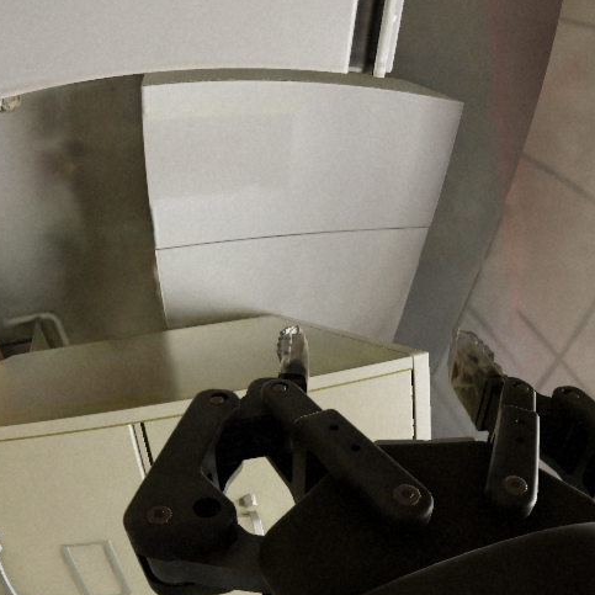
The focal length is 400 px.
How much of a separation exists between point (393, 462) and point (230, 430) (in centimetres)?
5.1

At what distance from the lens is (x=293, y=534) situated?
0.067 metres

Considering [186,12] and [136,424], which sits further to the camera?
[136,424]

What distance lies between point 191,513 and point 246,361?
0.458 metres

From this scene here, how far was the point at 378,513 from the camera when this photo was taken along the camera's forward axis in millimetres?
68

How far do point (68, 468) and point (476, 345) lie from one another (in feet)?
1.280

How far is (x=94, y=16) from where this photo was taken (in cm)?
16.1

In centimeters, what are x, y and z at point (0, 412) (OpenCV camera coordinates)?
(-35.1, 12.7, 36.1)

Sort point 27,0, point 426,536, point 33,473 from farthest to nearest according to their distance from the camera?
point 33,473 > point 27,0 > point 426,536

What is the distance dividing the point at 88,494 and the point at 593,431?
0.429 meters

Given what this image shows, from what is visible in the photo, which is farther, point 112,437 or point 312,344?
point 312,344

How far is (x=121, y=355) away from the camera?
2.268ft

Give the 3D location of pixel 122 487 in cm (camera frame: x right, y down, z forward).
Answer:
(-18.3, 19.3, 35.0)

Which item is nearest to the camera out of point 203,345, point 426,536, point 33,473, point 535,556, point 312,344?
point 535,556

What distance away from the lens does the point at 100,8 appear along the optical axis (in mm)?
159

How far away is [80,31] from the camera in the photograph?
163 millimetres

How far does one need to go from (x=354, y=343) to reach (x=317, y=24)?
0.438 metres

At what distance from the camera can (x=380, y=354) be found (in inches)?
18.76

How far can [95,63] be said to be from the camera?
0.587 ft

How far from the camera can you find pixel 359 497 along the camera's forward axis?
7.4 cm

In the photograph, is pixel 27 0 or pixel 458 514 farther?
pixel 27 0

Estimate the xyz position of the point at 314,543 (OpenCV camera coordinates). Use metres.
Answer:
(0.003, 0.046, 0.065)

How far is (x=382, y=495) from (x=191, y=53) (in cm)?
23.3
